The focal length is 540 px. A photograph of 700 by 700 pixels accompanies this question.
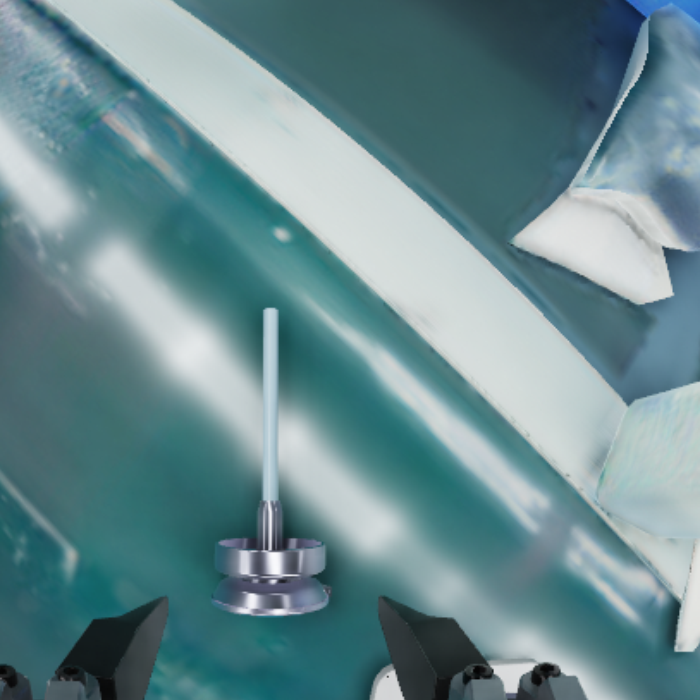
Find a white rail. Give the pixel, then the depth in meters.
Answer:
[319,169], 0.226 meters

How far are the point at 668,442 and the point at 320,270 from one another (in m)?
0.161

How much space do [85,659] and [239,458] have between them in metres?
0.123

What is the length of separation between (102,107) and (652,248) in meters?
0.289

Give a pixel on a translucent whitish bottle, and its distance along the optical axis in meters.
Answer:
(693, 437), 0.172 meters

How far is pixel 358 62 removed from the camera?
0.822 ft

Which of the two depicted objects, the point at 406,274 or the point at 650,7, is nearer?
the point at 406,274

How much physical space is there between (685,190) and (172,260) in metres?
0.228

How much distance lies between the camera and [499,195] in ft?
0.814

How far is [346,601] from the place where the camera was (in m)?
0.207

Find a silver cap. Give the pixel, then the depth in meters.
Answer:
(276, 592), 0.167 meters

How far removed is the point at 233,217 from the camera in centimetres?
22.6

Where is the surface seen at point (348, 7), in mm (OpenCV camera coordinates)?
(5, -189, 258)

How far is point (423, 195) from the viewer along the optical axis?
0.792ft

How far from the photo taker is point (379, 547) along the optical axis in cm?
21.3

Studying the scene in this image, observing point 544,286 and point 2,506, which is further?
point 544,286

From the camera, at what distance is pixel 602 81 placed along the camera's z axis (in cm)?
27.7

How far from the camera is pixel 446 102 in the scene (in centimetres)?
25.4

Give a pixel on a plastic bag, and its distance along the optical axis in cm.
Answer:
(652, 145), 20.0 cm

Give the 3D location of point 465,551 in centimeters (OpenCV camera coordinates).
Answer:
(5.1, 8.6, 21.8)

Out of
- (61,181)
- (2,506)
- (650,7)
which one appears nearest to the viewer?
(2,506)
